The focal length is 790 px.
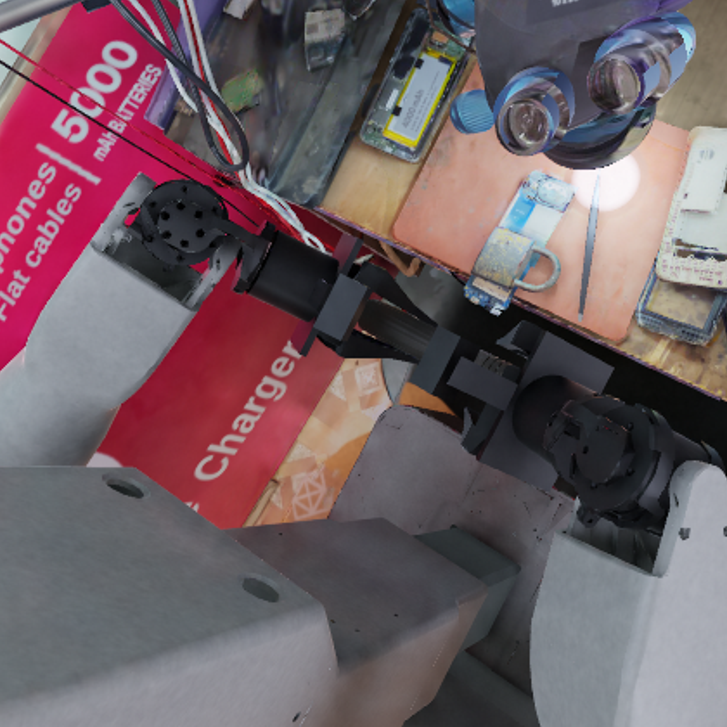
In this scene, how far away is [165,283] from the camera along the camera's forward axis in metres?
0.685

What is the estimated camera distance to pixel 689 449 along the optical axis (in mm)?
426

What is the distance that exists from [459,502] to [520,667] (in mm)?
245

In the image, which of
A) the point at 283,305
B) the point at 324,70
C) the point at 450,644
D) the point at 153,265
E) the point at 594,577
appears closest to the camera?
the point at 594,577

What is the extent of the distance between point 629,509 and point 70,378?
434 millimetres

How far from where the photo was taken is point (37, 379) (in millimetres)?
645

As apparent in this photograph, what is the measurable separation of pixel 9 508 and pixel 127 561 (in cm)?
6.6

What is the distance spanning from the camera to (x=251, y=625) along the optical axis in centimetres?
43.0

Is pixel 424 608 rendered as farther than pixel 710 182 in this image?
Yes

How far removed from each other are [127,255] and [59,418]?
14.1cm

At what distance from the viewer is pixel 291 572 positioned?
689 mm

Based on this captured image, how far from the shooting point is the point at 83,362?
630mm

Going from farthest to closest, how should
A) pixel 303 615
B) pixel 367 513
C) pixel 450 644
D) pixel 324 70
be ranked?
1. pixel 367 513
2. pixel 450 644
3. pixel 324 70
4. pixel 303 615

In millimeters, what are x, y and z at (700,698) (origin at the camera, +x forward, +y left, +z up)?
(408, -177, -176)

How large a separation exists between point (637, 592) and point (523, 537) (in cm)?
76.7

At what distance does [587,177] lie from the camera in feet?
2.325

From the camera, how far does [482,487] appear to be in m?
1.185

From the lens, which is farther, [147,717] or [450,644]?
[450,644]

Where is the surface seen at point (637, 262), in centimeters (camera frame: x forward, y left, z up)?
(67.9, -24.3, 9.0)

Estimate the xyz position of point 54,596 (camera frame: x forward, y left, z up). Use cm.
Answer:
(37.1, 13.6, -10.3)

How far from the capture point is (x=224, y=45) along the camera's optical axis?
87.1cm

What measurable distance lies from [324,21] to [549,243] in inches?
13.00

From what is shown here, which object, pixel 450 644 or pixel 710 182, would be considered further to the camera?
pixel 450 644
